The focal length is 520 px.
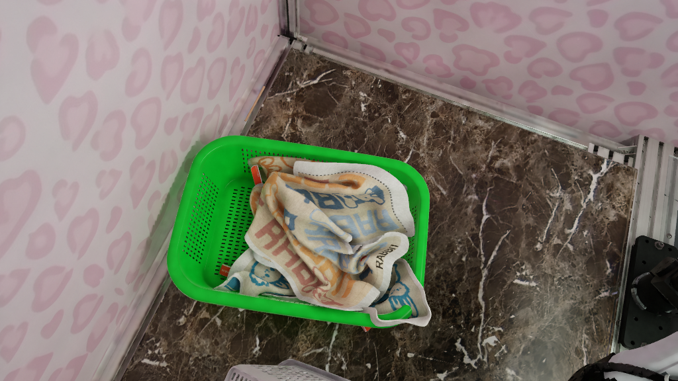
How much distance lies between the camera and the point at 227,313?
0.82 meters

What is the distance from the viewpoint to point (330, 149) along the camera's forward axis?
832 millimetres

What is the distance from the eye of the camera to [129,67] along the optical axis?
59.6cm

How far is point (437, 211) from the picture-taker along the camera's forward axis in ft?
3.00

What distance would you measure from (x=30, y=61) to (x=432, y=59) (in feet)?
2.48

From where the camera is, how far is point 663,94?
2.977ft

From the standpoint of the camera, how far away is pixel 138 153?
2.248 ft

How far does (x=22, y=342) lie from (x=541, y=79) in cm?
91.9

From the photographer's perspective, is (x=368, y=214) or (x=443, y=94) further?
(x=443, y=94)

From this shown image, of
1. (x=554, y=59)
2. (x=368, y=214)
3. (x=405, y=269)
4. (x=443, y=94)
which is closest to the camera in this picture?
(x=405, y=269)

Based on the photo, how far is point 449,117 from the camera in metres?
0.99

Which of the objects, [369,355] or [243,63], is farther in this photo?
[243,63]

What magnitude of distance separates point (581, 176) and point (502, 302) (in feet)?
0.97

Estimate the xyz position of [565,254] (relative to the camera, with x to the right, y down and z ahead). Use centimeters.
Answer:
(39.2, 11.1, 89.9)

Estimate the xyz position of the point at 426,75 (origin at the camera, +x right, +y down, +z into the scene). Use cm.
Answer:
(18.3, -24.0, 108.4)

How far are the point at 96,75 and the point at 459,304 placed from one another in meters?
0.63

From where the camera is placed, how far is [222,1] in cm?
76.3
